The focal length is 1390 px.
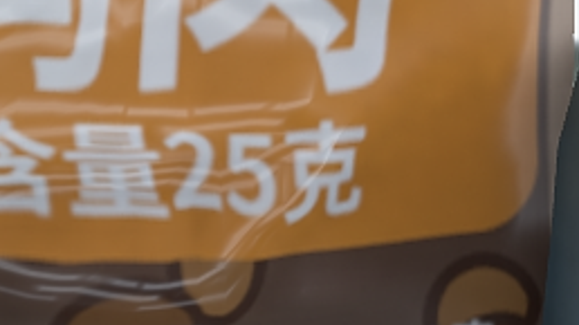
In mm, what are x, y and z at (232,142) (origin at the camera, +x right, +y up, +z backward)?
(-4, 1, -99)

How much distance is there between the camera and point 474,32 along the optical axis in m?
0.104

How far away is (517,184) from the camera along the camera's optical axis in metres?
0.110

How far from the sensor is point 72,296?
10.1cm

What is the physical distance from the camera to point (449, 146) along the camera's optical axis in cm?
10.7

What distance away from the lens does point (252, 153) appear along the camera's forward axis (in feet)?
0.328

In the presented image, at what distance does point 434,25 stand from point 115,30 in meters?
0.023

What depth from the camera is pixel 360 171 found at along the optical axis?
10.3 centimetres

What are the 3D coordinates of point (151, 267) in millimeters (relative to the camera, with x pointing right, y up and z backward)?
(-10, -8, -101)

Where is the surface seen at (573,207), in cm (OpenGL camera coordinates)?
(2.1, -0.3, -10.6)

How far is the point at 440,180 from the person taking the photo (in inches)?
4.21

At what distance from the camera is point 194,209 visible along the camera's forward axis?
0.334 ft

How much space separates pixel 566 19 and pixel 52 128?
0.128ft

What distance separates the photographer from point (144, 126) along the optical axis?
3.86 inches
